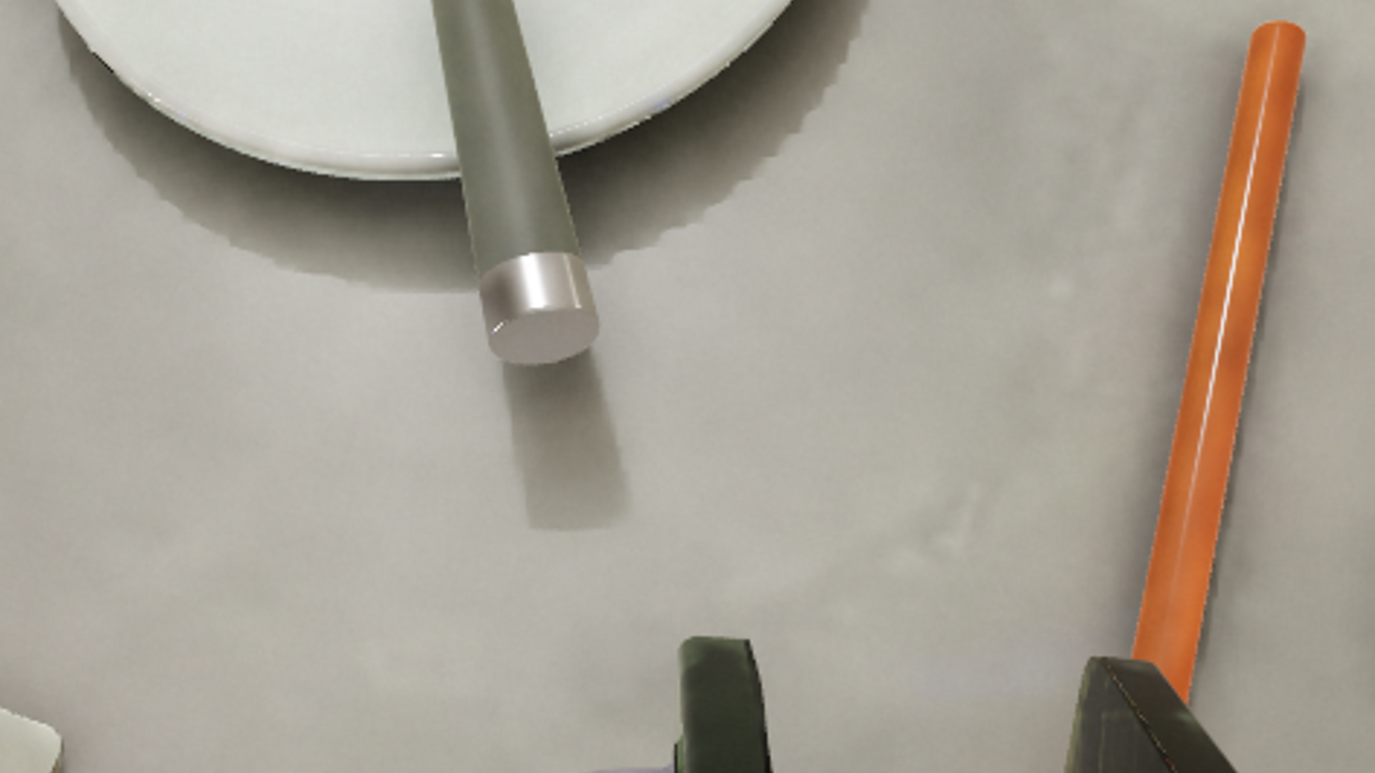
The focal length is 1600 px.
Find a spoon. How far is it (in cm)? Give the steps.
Location: (504, 108)
Endpoints: (456, 154), (548, 131)
Size in the image = √((548 - 456)² + (154 - 131)²) = 95 px
Real size ≈ 1.4 cm
Distance = focal length · real size / size in the image = 1600 · 1.4 / 95 = 23.6 cm
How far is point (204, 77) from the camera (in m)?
0.253
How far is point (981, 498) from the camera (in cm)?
23.5
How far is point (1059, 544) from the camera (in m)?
0.233
